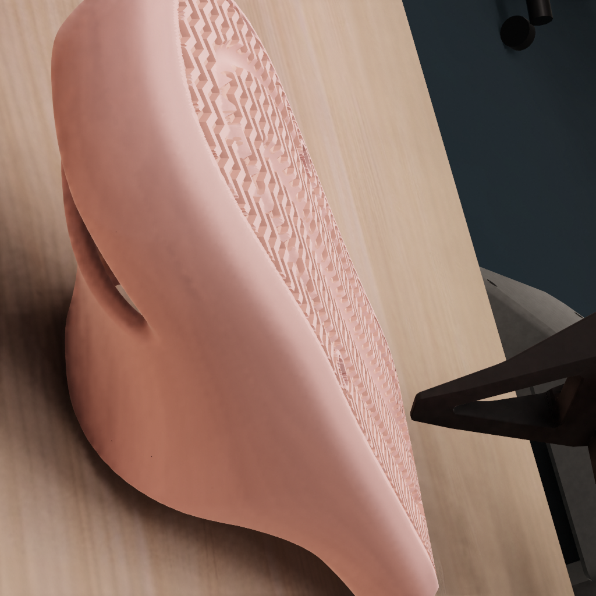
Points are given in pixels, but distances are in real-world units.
Straight-line distance, pixel column 204, row 302 to pixel column 95, row 238: 1.2 inches.
Straight-line distance, pixel column 315, row 266 to pixel column 288, row 46: 10.9 inches.
Straight-line distance, pixel column 223, row 518 to pixel column 155, row 12: 5.9 inches.
In this image, the depth of pixel column 223, row 518 is roughly 17.8 inches.
Pixel column 464, row 349 appears at a camera distance of 27.9 inches.
